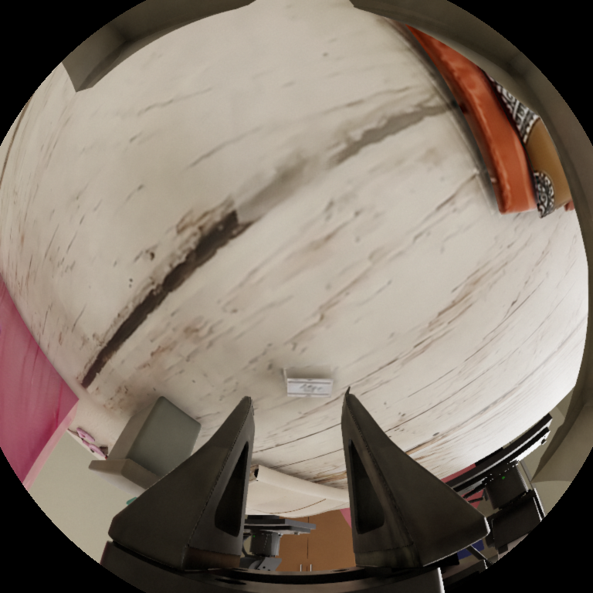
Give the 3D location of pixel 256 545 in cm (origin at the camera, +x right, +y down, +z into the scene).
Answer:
(-8.1, 50.5, 26.0)

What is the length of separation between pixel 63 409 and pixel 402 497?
0.922 ft

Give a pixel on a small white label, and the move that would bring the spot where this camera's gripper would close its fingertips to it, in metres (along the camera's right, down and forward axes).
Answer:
(293,384), offset (-0.002, -0.006, 0.010)

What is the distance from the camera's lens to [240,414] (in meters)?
0.08

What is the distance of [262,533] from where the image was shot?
0.29 m

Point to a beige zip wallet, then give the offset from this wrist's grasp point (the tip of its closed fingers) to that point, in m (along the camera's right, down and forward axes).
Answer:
(291, 491), offset (-0.005, 0.110, 0.045)

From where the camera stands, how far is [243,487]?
2.55 inches

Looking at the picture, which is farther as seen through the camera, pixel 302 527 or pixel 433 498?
pixel 302 527

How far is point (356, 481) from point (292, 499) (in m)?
0.13

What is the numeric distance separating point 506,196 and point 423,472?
0.10 meters

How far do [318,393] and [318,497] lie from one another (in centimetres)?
13.5

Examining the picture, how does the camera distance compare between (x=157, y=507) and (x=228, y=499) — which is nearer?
(x=157, y=507)

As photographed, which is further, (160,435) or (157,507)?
(160,435)

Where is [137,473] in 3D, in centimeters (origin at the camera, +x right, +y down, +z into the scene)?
(-7.1, 7.9, 6.3)

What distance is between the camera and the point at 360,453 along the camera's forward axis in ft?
0.20

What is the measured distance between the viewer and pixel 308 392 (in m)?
0.10

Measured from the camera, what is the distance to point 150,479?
0.215ft

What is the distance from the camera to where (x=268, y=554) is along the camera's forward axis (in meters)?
0.24

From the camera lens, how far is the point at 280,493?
139 mm
